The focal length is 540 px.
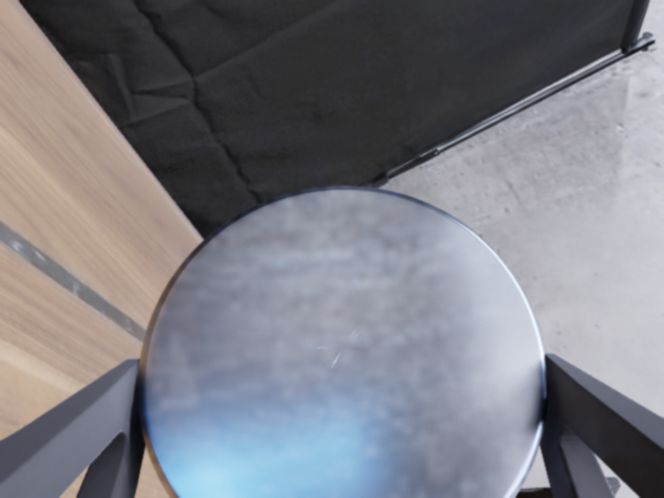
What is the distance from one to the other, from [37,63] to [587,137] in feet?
3.02

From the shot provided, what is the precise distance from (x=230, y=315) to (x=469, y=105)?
0.94m

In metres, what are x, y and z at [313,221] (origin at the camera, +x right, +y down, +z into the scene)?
(-0.004, -0.006, 0.125)

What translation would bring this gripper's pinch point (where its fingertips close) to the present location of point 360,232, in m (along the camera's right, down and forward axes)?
(0.005, -0.031, 0.008)

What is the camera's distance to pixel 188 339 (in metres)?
0.11

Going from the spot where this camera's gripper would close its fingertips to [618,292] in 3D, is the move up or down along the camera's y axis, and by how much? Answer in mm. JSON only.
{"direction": "down", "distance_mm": 40}

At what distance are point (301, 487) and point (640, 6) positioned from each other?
106.6cm

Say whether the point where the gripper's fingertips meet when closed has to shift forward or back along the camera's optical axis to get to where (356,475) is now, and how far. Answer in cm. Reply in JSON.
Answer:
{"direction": "back", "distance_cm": 1.8}

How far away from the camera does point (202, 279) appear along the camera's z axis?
118 millimetres

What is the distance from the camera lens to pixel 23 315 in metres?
0.34

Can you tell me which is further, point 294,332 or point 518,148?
point 518,148

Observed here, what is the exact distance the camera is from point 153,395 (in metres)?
0.10

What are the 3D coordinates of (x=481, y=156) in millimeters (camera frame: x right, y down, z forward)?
(292, -181, 1052)

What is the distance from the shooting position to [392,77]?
86.3cm

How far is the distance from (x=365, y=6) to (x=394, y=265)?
714 millimetres

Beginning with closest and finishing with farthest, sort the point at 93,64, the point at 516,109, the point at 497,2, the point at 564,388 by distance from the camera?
the point at 564,388
the point at 93,64
the point at 497,2
the point at 516,109

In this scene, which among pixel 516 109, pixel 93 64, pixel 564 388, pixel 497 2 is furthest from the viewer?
pixel 516 109

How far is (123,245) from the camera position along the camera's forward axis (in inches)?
20.43

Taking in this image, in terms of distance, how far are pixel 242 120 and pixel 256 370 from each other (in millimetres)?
728

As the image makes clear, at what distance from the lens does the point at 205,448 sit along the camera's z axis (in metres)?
0.10

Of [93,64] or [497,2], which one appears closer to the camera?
[93,64]

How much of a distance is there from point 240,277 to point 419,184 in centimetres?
95.9

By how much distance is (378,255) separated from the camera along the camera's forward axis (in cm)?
12.1

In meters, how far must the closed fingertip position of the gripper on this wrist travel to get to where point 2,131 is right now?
0.38

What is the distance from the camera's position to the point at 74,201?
1.485 feet

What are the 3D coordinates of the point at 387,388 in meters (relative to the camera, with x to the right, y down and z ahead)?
(0.011, 0.027, 0.106)

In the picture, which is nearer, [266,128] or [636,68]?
[266,128]
